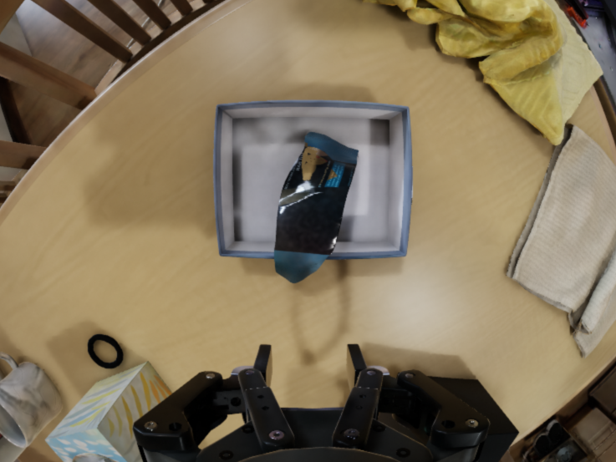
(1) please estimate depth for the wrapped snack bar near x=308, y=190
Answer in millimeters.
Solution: 255
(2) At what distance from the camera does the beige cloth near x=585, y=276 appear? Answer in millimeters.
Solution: 319
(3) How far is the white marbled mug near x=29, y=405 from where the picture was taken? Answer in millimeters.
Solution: 280
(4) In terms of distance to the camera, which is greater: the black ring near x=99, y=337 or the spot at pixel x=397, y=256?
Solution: black ring near x=99, y=337
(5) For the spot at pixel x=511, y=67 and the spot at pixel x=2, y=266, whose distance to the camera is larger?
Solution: spot at pixel x=2, y=266
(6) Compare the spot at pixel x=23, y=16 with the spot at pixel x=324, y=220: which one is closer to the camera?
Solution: spot at pixel x=324, y=220
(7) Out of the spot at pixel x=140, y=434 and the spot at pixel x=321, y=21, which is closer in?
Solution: spot at pixel x=140, y=434
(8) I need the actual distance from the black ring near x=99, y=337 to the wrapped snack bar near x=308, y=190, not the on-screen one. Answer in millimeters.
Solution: 308
